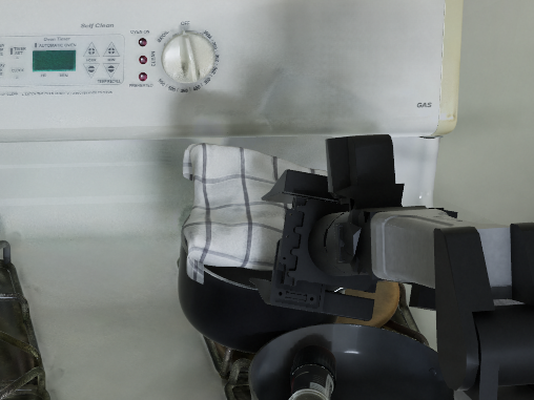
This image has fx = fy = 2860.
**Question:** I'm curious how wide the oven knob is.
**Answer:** 0.05 m.

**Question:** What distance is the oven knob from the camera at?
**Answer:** 2.87 m.

